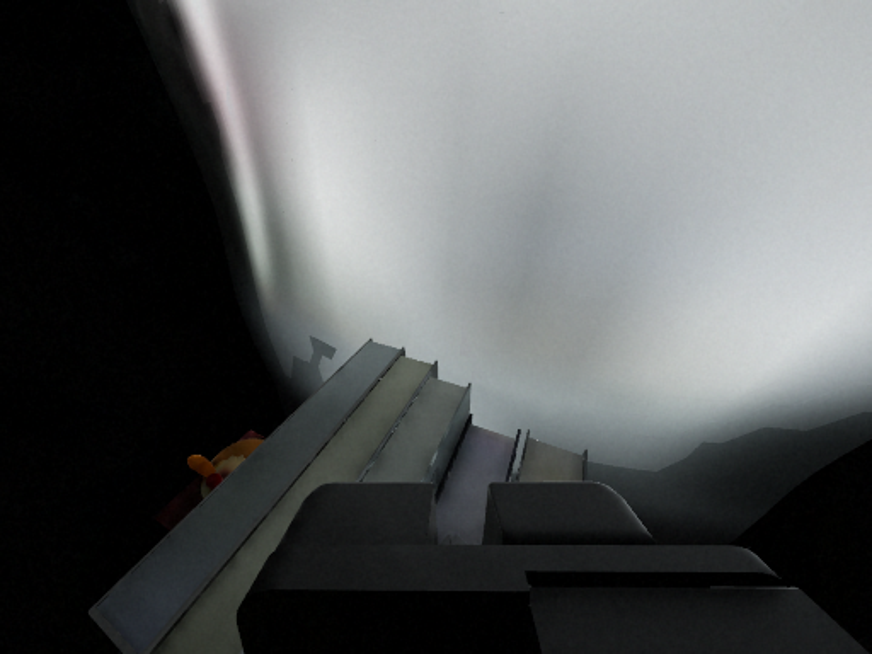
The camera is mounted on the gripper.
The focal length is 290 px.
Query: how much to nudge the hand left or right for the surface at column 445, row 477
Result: left 3 mm
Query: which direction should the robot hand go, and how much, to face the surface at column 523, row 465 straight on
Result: right 43 mm / up 10 mm
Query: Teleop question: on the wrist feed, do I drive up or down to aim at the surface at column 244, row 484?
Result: up
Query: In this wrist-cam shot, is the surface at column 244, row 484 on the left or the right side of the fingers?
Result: left
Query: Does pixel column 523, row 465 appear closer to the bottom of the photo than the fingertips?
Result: no
